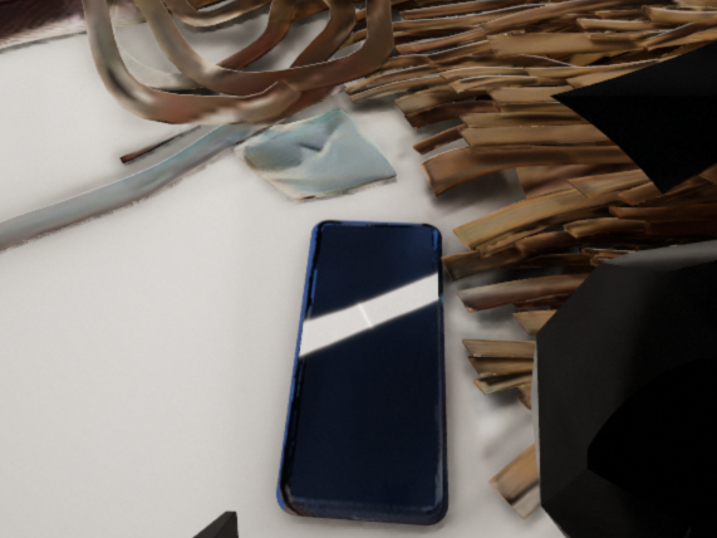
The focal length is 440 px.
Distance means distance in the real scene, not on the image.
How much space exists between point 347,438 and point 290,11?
0.35 metres

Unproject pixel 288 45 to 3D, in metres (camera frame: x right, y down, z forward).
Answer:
(-0.061, -0.193, 0.381)

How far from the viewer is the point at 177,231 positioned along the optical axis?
11.63 inches

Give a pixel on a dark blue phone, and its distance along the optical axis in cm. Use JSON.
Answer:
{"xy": [383, 282], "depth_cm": 26.0}

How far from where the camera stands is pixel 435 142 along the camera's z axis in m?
0.30

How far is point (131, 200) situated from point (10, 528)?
0.648ft

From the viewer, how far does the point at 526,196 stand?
0.29 meters

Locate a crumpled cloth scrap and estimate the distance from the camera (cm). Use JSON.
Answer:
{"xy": [300, 150], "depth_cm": 32.2}

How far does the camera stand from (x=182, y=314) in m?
0.27

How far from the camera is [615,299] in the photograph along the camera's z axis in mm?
17

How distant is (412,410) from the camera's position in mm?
225

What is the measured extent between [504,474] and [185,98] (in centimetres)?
29.6

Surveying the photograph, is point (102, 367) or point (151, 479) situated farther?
point (102, 367)

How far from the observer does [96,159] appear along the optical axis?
32.9 cm

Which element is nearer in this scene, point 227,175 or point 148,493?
point 148,493

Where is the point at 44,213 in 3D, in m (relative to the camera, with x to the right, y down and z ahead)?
(-0.216, -0.039, 0.305)

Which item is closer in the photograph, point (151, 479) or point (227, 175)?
point (151, 479)

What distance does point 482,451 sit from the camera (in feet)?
0.73

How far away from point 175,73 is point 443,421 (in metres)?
0.33
